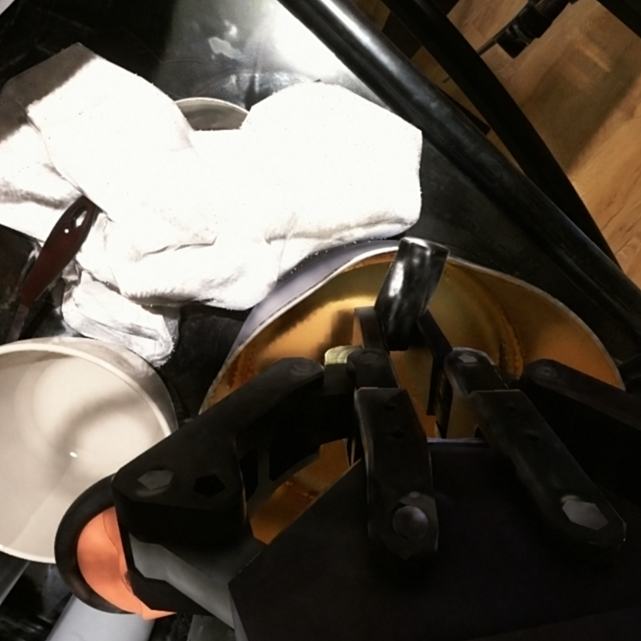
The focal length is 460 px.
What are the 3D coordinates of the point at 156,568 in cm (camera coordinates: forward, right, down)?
(8.3, -2.9, 4.4)

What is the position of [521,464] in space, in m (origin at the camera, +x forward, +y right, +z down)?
(0.083, 0.036, 0.026)

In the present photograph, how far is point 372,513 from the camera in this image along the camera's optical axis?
0.235ft

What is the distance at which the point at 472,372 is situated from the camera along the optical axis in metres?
0.12

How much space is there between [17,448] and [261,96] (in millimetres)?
311

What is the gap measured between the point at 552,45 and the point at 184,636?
1.38 metres

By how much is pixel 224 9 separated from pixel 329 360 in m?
0.28

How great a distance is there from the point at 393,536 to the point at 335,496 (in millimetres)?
19

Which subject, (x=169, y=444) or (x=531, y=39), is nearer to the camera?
(x=169, y=444)

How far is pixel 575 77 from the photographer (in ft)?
3.78

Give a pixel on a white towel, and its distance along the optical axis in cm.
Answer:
(195, 214), 26.4 cm

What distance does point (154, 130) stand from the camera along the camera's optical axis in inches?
10.44

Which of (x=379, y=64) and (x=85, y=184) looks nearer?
(x=85, y=184)

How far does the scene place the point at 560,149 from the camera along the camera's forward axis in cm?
119.7

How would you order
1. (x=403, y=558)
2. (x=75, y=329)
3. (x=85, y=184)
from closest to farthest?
(x=403, y=558) < (x=85, y=184) < (x=75, y=329)

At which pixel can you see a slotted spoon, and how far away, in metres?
(46, 269), 0.294 metres

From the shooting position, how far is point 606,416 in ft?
0.35

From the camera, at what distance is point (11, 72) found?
303mm

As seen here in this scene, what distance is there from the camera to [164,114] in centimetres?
26.7
